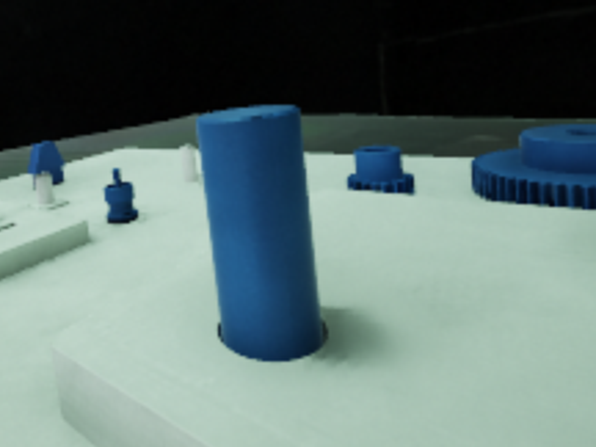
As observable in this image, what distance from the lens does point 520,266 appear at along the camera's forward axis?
4.11 inches

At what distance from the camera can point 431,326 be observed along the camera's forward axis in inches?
3.30

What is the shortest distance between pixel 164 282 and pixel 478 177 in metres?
0.130

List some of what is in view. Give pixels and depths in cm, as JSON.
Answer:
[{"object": "blue peg", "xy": [263, 155], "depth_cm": 6.4}]

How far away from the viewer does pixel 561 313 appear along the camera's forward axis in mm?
89

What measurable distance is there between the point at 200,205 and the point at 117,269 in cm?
6.5

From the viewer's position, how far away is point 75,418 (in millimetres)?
75

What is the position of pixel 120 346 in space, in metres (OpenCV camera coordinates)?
(-0.030, 0.020, 0.074)

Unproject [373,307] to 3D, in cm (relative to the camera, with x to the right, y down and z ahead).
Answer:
(0.9, 1.2, 8.9)

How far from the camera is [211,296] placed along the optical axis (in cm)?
9.1

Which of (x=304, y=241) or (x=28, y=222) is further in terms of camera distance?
(x=28, y=222)

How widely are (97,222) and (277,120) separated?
0.139 m

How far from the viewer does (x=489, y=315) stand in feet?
0.287

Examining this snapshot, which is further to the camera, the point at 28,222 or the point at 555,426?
the point at 28,222

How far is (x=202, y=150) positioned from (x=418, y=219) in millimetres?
75

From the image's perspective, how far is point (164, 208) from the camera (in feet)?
0.628

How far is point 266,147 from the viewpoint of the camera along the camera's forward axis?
64mm
